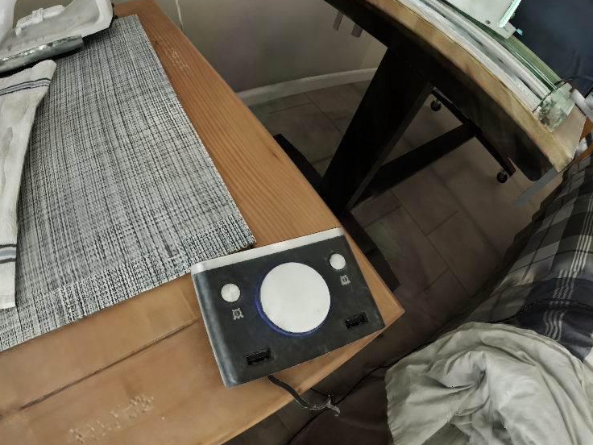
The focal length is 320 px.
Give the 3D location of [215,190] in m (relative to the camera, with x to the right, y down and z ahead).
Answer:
(-0.069, -0.027, 0.263)

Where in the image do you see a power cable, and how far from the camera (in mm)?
[320,406], 221 mm

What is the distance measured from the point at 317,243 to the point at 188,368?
0.403ft

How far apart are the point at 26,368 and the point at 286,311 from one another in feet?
0.667

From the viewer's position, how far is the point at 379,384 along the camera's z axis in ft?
2.113

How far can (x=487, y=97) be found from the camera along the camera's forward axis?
389 mm

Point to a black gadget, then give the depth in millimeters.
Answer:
[285, 328], 155 millimeters

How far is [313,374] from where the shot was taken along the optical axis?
0.690 feet

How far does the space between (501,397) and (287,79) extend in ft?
4.320

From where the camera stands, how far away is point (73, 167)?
240 mm

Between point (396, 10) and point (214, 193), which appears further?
point (396, 10)

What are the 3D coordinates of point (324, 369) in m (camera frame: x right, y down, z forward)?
(0.021, 0.108, 0.215)

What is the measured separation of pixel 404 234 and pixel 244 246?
956 millimetres

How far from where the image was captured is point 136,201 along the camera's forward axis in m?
0.241

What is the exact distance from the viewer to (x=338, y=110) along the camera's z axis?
1.358 meters

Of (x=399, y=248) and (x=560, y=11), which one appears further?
(x=399, y=248)

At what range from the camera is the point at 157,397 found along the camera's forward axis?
175 millimetres

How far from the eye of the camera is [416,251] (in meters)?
1.071

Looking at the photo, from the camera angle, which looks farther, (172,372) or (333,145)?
(333,145)
